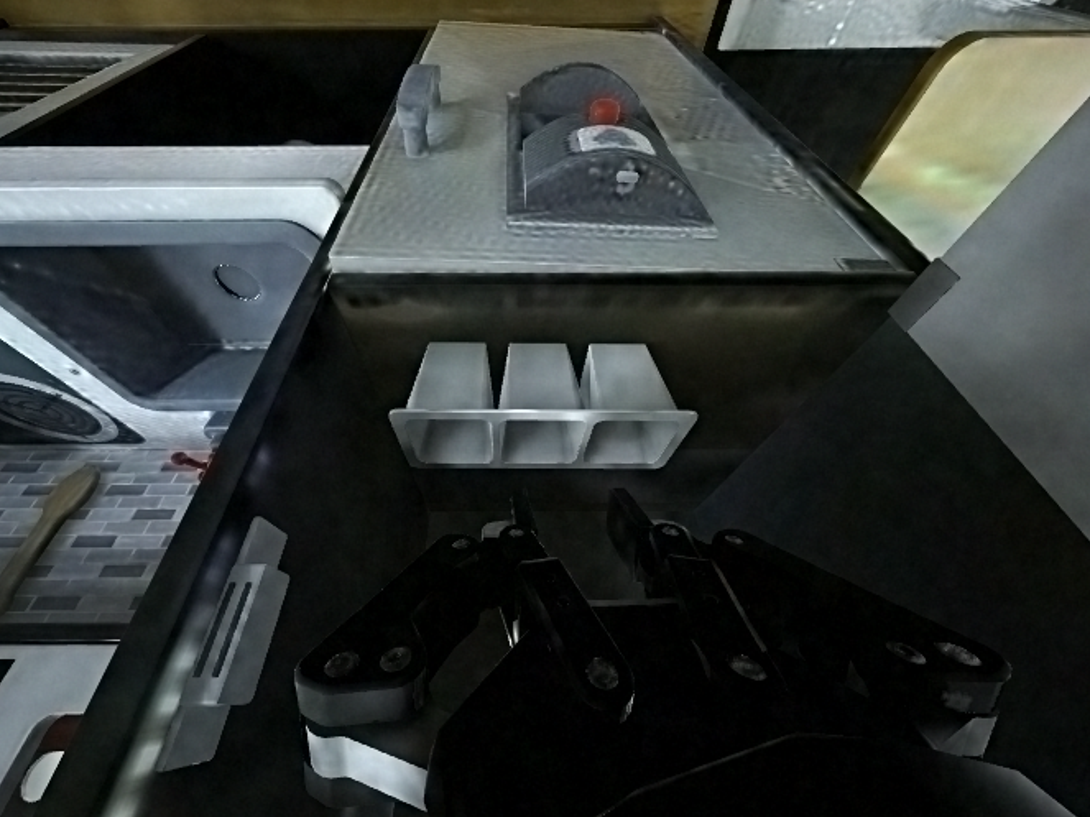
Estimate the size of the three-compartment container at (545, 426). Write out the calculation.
Real size ≈ 12.2 cm
Opposite edges: (406, 405), (675, 405)
Apparent size = 675 − 406 = 269 px
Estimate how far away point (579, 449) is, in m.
0.190
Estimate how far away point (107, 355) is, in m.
0.331
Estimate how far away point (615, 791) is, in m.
0.052
